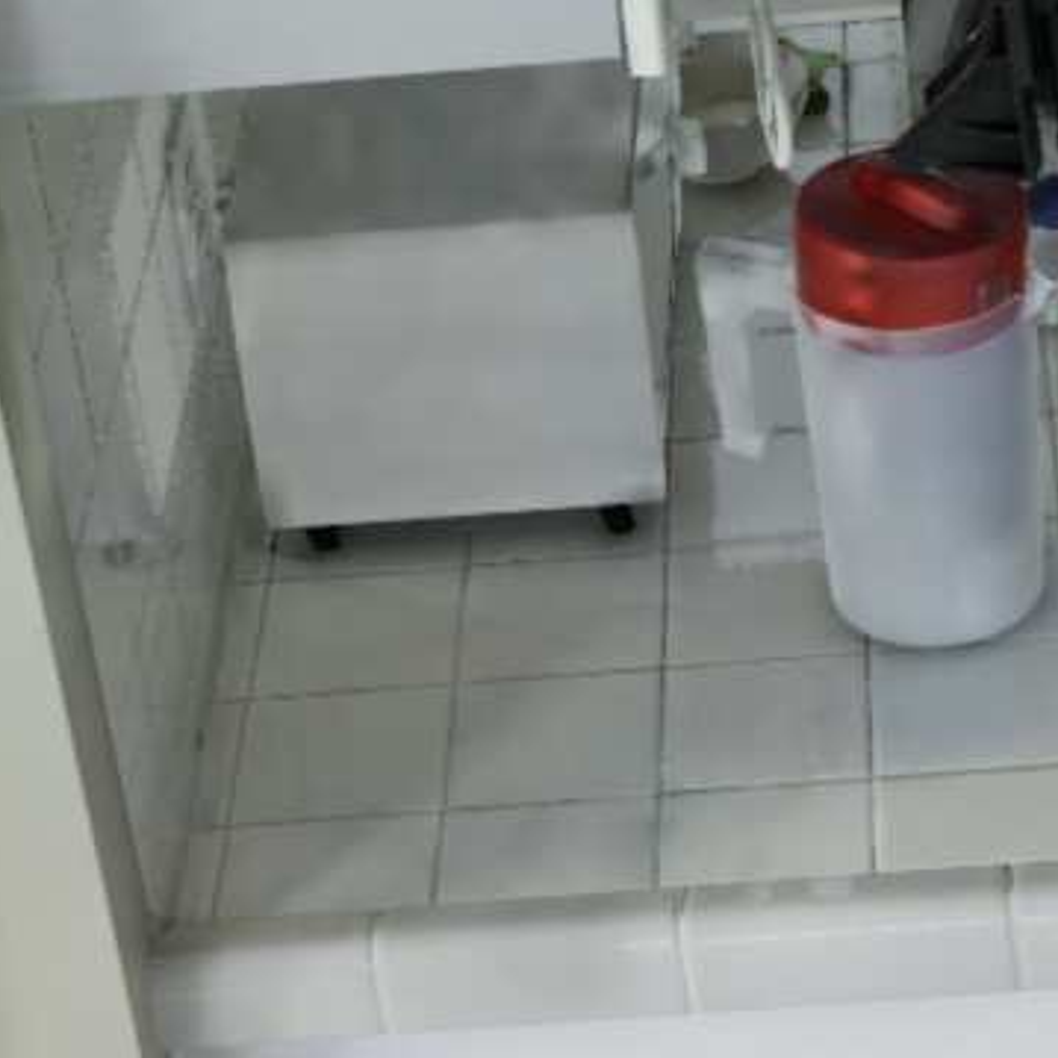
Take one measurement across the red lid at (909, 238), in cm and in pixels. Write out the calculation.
Actual size ~ 12.0 cm
Opposite edges: (793, 238), (1028, 238)
Size in the image = 1028 - 793 = 235 px
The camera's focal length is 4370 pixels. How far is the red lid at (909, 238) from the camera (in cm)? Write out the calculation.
Distance = focal length * actual size / size in the image = 4370 * 12.0 / 235 = 223.1 cm
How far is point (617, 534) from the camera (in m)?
2.459
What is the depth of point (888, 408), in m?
2.253
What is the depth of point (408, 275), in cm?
236.6
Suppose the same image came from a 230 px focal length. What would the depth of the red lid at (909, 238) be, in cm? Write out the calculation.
Distance = focal length * actual size / size in the image = 230 * 12.0 / 235 = 11.7 cm
